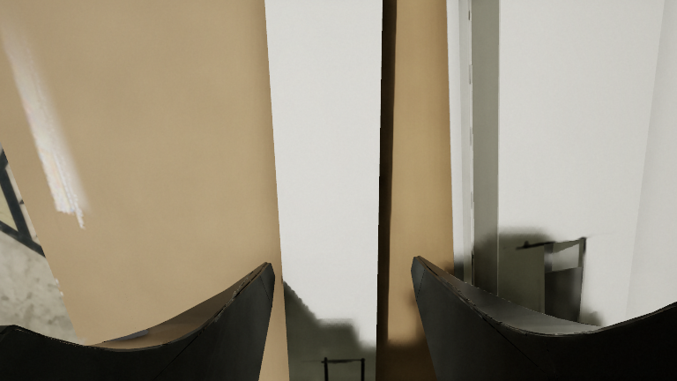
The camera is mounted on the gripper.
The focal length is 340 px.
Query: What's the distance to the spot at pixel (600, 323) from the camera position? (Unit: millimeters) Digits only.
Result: 109
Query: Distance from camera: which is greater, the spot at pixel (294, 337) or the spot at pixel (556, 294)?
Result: spot at pixel (294, 337)
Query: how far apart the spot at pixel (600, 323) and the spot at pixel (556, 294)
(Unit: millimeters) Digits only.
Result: 18
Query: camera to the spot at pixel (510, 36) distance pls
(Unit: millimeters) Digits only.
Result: 86
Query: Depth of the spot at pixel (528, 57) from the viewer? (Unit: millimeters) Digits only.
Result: 87
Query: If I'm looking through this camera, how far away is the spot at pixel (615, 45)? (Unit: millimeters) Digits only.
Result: 87
